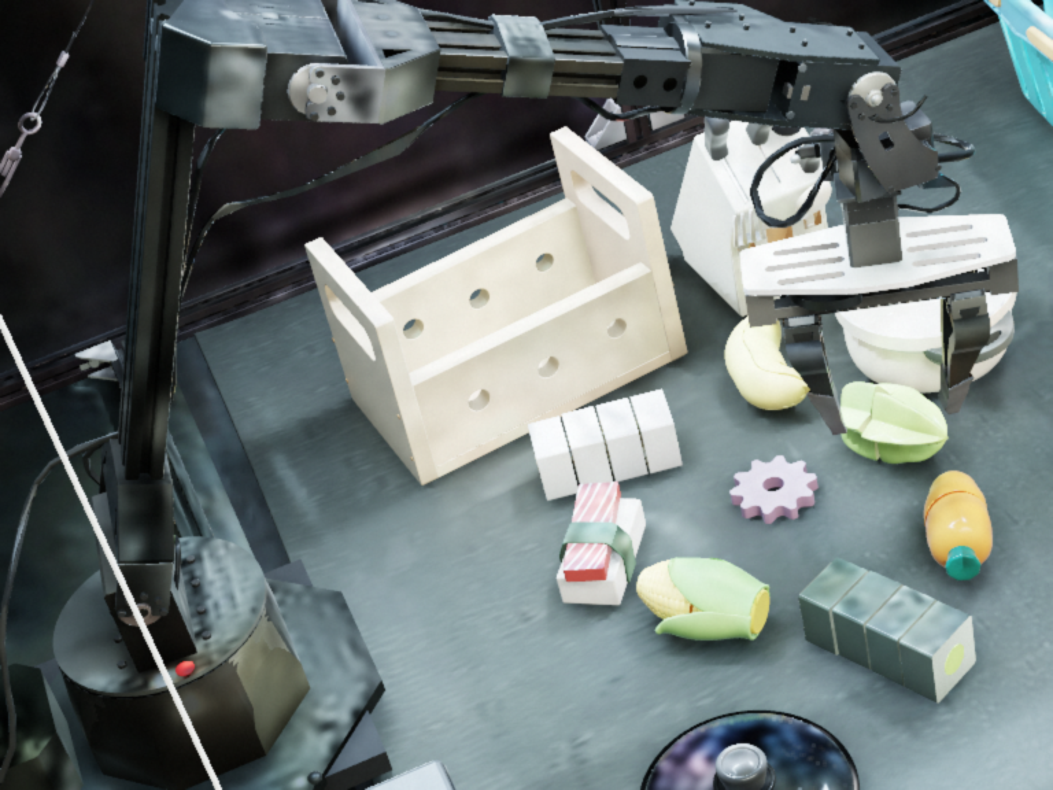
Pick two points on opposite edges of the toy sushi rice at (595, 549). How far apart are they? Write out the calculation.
Real span ≈ 4.6 cm
Endpoints: (563, 541), (634, 559)
Span in pixels = √((634 - 563)² + (559 - 541)²) = 73 px
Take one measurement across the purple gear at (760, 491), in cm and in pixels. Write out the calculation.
Real span ≈ 5.4 cm
Endpoints: (730, 497), (816, 481)
Span in pixels = √((816 - 730)² + (497 - 481)²) = 87 px
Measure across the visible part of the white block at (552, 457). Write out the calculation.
Real span ≈ 5.1 cm
Endpoints: (543, 420), (562, 496)
Span in pixels = √((562 - 543)² + (496 - 420)²) = 78 px
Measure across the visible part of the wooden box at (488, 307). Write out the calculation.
Real span ≈ 23.8 cm
Endpoints: (344, 373), (660, 230)
Span in pixels = √((660 - 344)² + (373 - 230)²) = 347 px
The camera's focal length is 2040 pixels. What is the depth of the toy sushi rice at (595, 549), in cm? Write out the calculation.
Distance from the camera = focal length · real span / span in pixels = 2040 · 4.6 / 73 = 128.5 cm
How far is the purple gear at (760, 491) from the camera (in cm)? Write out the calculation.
Distance from the camera = focal length · real span / span in pixels = 2040 · 5.4 / 87 = 126.6 cm
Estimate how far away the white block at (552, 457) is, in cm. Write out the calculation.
Distance from the camera = focal length · real span / span in pixels = 2040 · 5.1 / 78 = 133.4 cm
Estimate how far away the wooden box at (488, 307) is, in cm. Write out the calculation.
Distance from the camera = focal length · real span / span in pixels = 2040 · 23.8 / 347 = 139.9 cm
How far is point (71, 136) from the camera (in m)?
1.449
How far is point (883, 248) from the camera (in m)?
1.118
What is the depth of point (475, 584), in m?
1.259
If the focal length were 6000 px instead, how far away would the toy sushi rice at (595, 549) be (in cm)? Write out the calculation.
Distance from the camera = focal length · real span / span in pixels = 6000 · 4.6 / 73 = 378.1 cm
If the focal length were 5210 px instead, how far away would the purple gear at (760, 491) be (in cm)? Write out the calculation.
Distance from the camera = focal length · real span / span in pixels = 5210 · 5.4 / 87 = 323.4 cm
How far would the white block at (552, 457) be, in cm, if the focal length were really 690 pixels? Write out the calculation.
Distance from the camera = focal length · real span / span in pixels = 690 · 5.1 / 78 = 45.1 cm
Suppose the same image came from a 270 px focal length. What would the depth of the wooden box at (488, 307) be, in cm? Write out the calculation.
Distance from the camera = focal length · real span / span in pixels = 270 · 23.8 / 347 = 18.5 cm
